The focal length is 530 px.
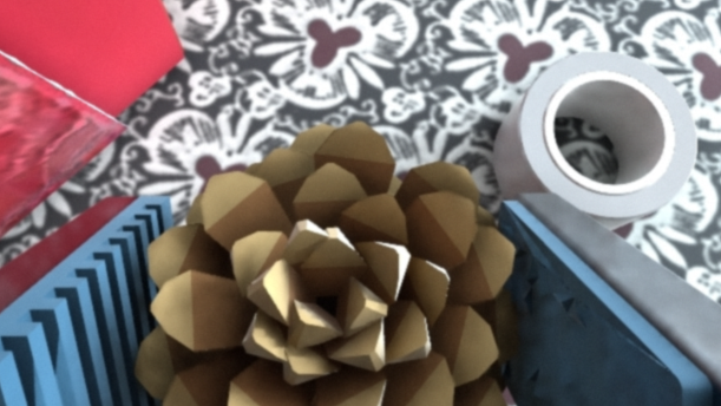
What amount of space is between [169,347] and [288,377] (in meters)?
0.019

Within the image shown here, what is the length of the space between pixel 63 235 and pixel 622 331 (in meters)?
0.056

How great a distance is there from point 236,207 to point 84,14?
0.074m

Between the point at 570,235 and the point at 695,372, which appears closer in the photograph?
the point at 695,372

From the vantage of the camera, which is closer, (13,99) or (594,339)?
(594,339)

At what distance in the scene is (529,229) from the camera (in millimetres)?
63

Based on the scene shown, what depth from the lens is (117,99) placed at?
0.429ft

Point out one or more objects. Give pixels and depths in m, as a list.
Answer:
- small tape roll (572, 82): 0.124 m

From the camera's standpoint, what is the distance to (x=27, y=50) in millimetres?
102

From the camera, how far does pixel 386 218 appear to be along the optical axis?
52mm

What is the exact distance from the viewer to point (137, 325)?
59mm

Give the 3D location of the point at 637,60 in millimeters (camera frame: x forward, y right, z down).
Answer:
(126, 62, -31)

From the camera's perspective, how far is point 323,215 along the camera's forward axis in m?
0.056

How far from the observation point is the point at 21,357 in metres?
0.037

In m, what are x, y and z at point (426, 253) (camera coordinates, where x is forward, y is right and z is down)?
(0.057, 0.007, 0.006)

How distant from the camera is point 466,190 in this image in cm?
6.4

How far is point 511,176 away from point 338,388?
9.0 centimetres
